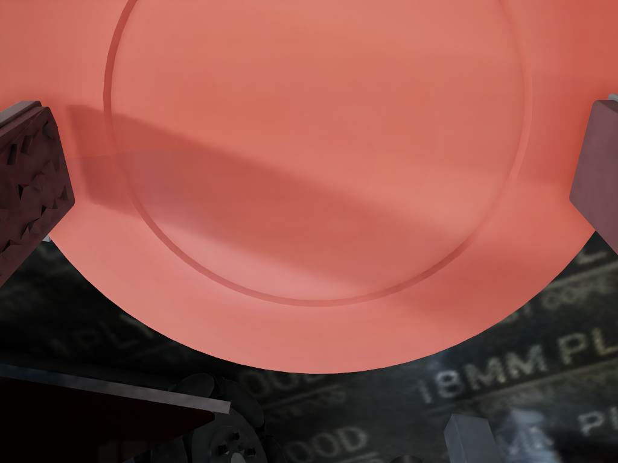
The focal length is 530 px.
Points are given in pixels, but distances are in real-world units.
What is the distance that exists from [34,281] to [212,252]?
329 millimetres

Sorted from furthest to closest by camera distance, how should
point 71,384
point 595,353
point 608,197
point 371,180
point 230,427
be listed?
point 595,353
point 230,427
point 71,384
point 371,180
point 608,197

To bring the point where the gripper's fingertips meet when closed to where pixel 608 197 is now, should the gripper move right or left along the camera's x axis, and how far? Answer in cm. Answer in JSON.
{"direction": "right", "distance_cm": 4.6}

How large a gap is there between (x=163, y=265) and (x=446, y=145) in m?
0.07

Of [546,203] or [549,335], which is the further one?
[549,335]

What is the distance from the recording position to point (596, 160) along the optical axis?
8.9cm

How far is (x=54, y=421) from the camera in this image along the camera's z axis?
0.28m

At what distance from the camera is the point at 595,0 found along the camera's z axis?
0.09m

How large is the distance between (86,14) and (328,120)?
0.05 meters

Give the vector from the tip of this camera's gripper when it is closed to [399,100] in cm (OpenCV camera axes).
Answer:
(1.5, -1.0, 0.2)

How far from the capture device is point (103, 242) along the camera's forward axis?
4.46 inches

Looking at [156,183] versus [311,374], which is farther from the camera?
[311,374]

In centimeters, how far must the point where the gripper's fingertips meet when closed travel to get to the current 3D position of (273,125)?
1.2

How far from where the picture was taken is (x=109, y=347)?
0.42 meters

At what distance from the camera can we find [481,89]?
0.317ft

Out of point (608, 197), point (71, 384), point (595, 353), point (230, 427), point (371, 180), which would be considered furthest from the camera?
point (595, 353)

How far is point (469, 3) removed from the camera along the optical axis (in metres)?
0.09

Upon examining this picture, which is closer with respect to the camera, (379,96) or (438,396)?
(379,96)

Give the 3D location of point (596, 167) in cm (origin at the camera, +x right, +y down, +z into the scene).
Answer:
(4.8, -1.1, 8.9)

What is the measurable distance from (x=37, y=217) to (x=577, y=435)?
495mm

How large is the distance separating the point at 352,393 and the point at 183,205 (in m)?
0.36

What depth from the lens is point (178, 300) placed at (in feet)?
0.40

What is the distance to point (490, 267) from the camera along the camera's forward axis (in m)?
0.11

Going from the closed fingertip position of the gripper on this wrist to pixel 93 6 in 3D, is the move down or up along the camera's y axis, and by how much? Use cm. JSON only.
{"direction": "up", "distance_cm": 2.4}

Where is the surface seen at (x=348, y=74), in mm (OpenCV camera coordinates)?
(7, -29, 96)

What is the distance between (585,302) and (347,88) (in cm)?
35.7

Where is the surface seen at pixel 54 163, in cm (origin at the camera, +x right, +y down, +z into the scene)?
(-4.5, -1.2, 9.4)
